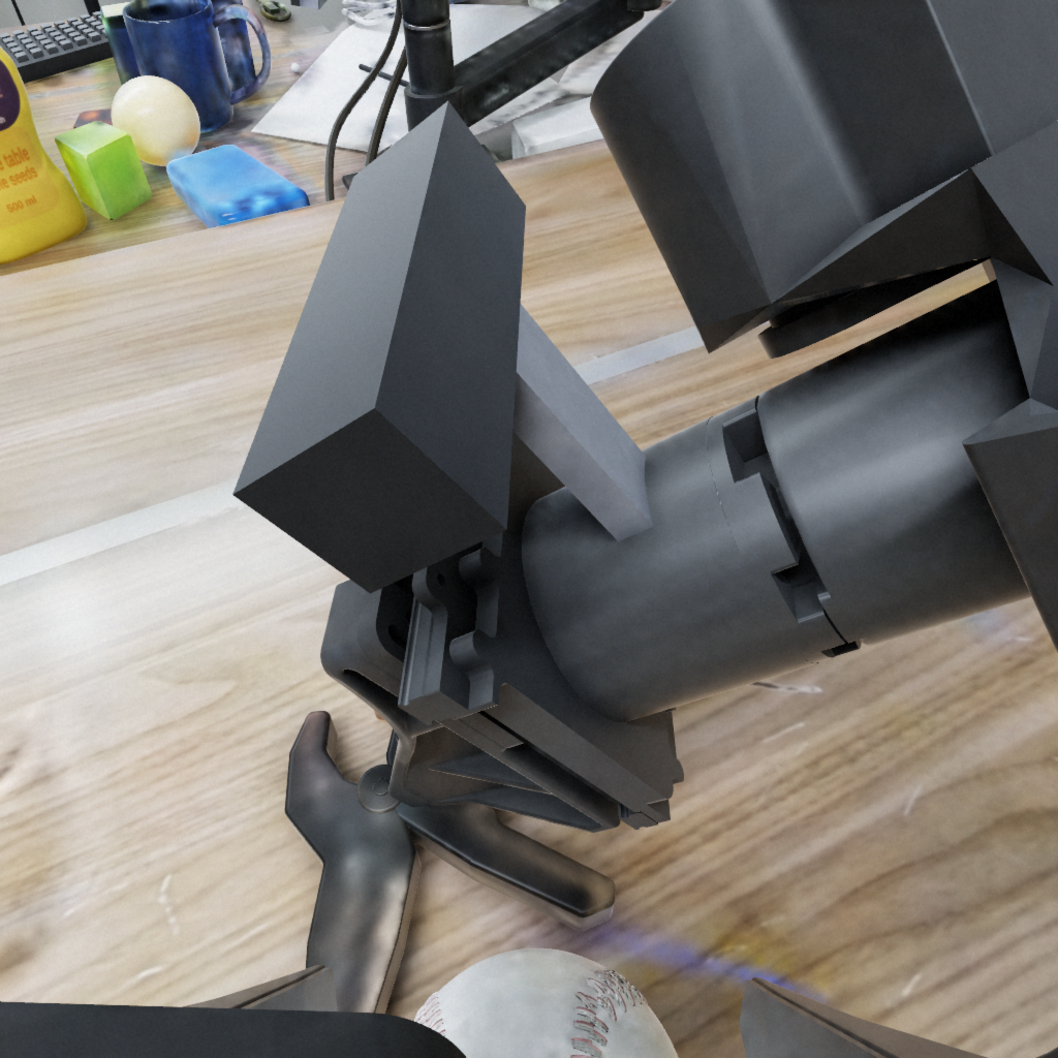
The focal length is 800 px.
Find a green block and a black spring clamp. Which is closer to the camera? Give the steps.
Green block: at (96, 178), depth ~ 64.5 cm
Black spring clamp: at (347, 923), depth ~ 23.8 cm
Compare the depths: 23.8 < 64.5
Closer: black spring clamp
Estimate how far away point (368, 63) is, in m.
0.90
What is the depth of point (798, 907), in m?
0.26
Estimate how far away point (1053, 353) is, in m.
0.11
